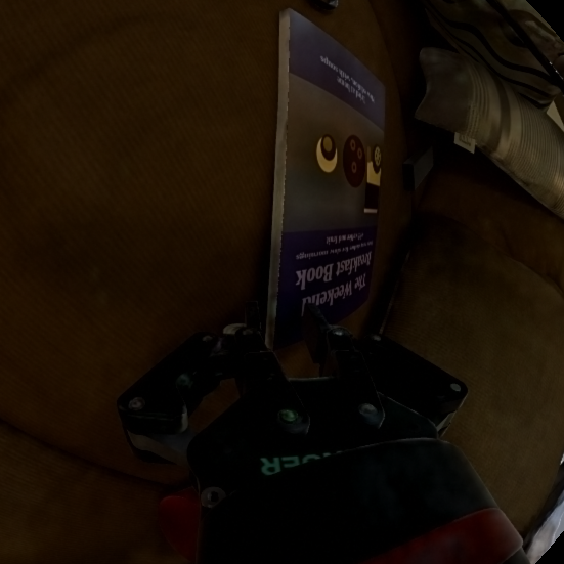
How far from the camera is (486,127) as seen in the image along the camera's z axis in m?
0.287

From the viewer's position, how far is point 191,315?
143 millimetres

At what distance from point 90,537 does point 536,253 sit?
2.380ft

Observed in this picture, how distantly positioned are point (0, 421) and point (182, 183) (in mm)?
158

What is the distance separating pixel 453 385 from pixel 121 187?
0.512 feet

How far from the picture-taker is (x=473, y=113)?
0.920 ft

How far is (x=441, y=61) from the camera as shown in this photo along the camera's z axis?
292mm

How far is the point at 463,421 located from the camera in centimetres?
20.0

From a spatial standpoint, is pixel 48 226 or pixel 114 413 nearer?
pixel 48 226

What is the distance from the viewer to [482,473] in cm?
17.4

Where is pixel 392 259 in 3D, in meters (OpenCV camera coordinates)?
(0.161, -0.033, 0.376)

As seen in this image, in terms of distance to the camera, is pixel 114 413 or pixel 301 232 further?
pixel 301 232

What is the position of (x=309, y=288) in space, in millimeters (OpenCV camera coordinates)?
(19, 4, 188)

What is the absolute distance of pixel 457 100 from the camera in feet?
0.911

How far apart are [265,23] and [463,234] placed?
1.223ft

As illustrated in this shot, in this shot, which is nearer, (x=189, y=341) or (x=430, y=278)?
(x=189, y=341)

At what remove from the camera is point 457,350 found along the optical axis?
0.770ft
